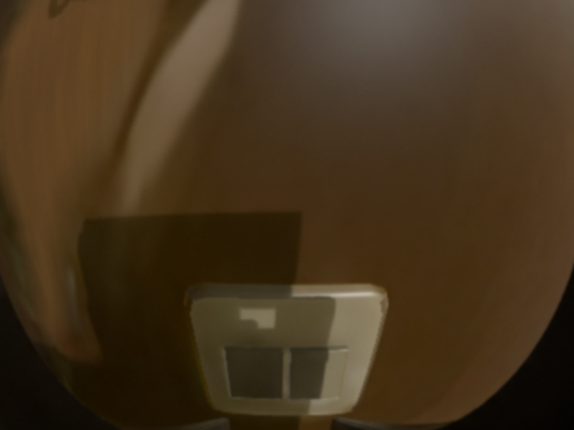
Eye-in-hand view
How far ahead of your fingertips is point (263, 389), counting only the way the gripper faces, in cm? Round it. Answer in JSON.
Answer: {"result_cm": 2}
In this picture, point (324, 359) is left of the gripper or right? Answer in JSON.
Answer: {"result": "right"}
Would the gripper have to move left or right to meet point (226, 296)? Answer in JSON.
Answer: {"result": "left"}
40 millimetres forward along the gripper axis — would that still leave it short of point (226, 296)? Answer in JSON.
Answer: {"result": false}
